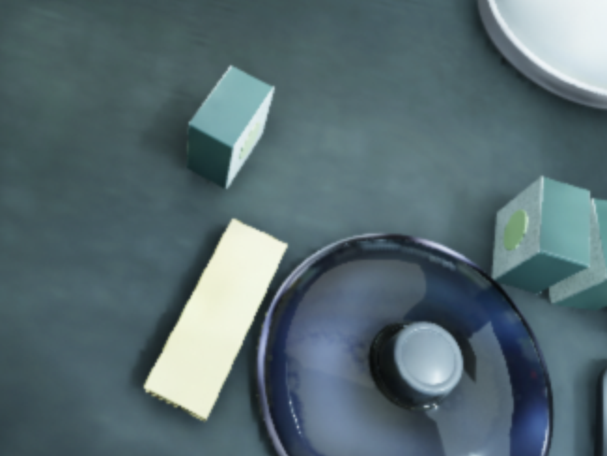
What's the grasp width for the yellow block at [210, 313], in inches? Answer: 1.0 in.
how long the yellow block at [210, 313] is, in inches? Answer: 3.0 in.
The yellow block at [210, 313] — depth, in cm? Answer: 22.1 cm.
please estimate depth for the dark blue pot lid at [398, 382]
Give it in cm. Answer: 20.6 cm.
